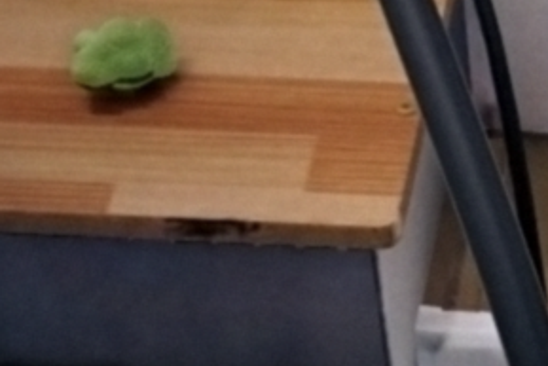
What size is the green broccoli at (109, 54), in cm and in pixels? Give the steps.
True size ≈ 3.7 cm
Opposite edges: (75, 54), (173, 54)
Size in pixels = 173 − 75 = 98 px
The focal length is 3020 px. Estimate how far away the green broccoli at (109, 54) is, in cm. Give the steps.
Depth = focal length × true size / size in pixels = 3020 × 3.7 / 98 = 114.0 cm
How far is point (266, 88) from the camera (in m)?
1.127
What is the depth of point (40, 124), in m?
1.117
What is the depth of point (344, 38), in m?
1.147
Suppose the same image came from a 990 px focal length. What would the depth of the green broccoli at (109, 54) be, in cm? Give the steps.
Depth = focal length × true size / size in pixels = 990 × 3.7 / 98 = 37.4 cm
